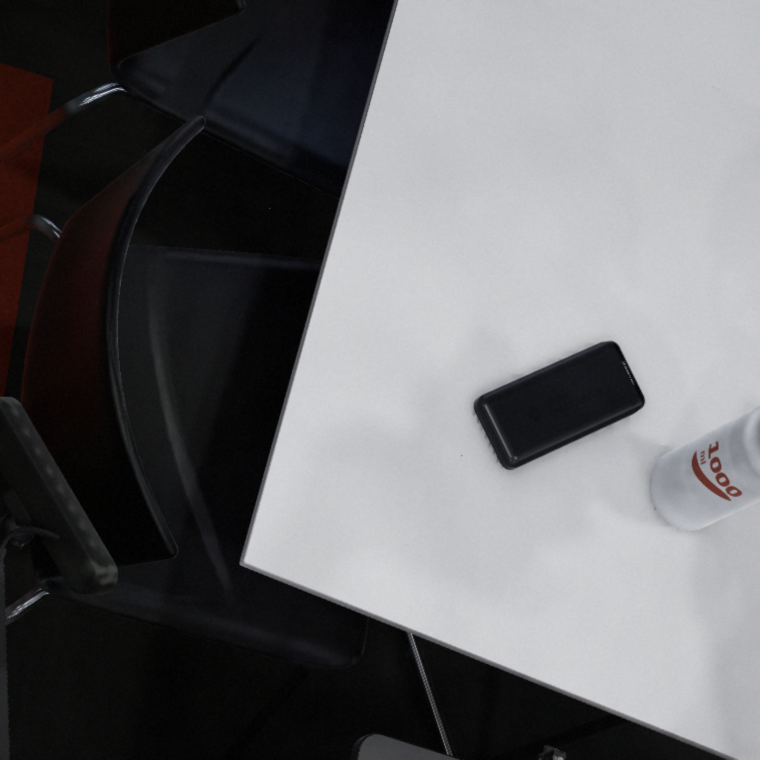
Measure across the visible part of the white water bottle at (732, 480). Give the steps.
True size ≈ 8.9 cm
Endpoints: (708, 432), (746, 507)
Size in pixels = √((746 - 708)² + (507 - 432)²) = 84 px
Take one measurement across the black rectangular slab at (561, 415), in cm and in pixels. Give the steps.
True size ≈ 8.6 cm
Endpoints: (540, 369), (574, 442)
Size in pixels = √((574 - 540)² + (442 - 369)²) = 81 px
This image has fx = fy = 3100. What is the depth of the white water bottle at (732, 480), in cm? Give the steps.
Distance = focal length × true size / size in pixels = 3100 × 8.9 / 84 = 328.5 cm
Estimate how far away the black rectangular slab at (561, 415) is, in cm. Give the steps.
Distance = focal length × true size / size in pixels = 3100 × 8.6 / 81 = 329.1 cm
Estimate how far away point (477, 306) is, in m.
3.345
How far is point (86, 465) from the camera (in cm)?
311.3
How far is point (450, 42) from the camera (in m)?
3.429
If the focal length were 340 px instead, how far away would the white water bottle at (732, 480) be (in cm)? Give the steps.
Distance = focal length × true size / size in pixels = 340 × 8.9 / 84 = 36.0 cm
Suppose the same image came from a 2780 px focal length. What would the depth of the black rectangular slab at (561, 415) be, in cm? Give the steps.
Distance = focal length × true size / size in pixels = 2780 × 8.6 / 81 = 295.2 cm
